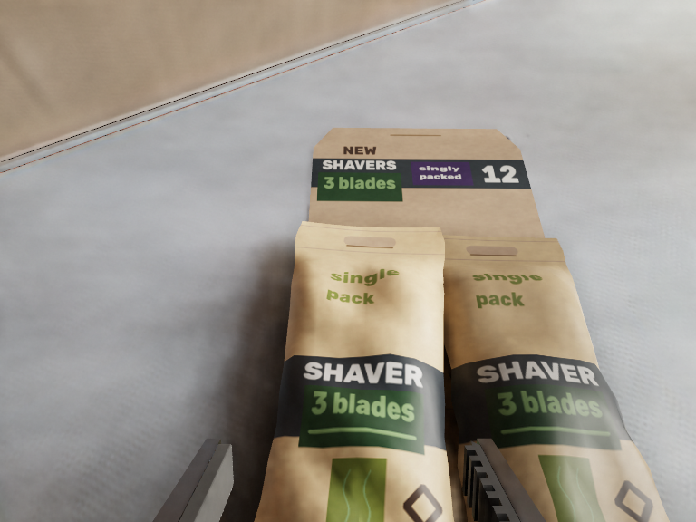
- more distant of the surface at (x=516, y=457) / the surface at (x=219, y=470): the surface at (x=516, y=457)
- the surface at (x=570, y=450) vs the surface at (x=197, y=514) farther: the surface at (x=570, y=450)
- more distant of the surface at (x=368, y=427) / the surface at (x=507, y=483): the surface at (x=368, y=427)
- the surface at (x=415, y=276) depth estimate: 16.4 cm
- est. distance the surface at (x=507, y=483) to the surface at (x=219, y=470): 6.2 cm
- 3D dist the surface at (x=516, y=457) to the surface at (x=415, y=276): 6.9 cm
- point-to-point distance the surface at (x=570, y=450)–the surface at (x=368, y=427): 6.2 cm
